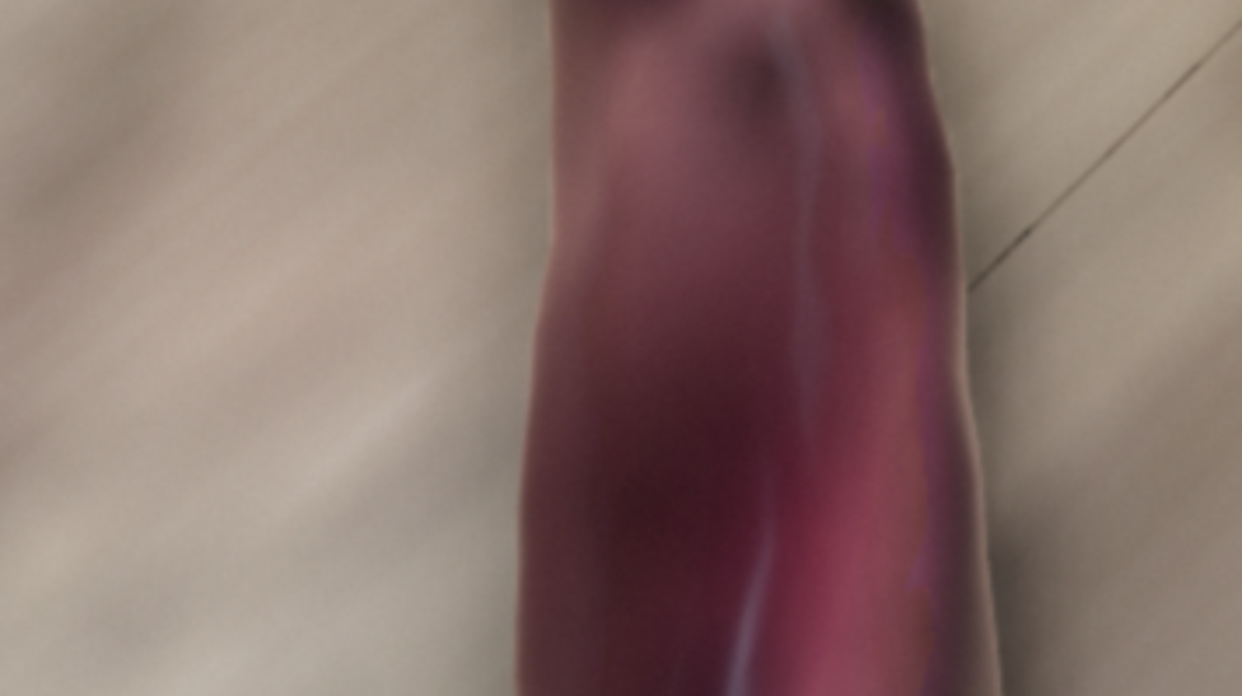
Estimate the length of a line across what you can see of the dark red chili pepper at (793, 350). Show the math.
Physical size ≈ 3.4 cm
Opposite edges: (532, 355), (965, 348)
Size in pixels = √((965 - 532)² + (355 - 348)²) = 433 px
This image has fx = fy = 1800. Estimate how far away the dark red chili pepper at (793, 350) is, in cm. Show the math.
Distance from the camera = focal length × physical size / size in pixels = 1800 × 3.4 / 433 = 14.1 cm
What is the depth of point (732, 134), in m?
0.138
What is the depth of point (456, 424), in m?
0.164
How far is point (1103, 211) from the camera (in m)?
0.170
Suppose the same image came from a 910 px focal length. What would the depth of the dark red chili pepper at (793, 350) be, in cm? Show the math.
Distance from the camera = focal length × physical size / size in pixels = 910 × 3.4 / 433 = 7.1 cm
